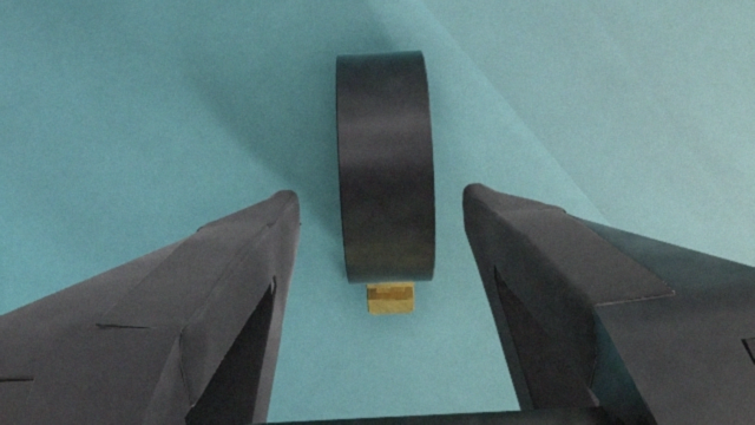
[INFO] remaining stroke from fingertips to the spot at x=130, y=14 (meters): 0.05
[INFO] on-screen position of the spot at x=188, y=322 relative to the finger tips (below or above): below
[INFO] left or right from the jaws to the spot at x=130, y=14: left
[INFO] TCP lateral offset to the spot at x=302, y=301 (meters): 0.02 left
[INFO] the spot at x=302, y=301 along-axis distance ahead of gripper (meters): 0.04
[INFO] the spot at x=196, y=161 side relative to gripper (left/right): left
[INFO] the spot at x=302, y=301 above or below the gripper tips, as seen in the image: below
